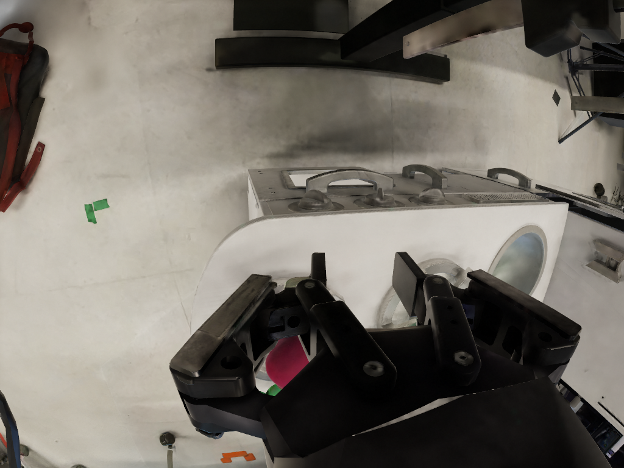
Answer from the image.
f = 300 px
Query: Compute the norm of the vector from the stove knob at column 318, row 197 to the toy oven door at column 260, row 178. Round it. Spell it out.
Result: Twenty-one centimetres.
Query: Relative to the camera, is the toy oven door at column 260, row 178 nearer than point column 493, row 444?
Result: No.
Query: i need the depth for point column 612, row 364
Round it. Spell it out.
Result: Twenty-seven centimetres.
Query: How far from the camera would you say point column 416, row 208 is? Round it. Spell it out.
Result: Thirty centimetres.
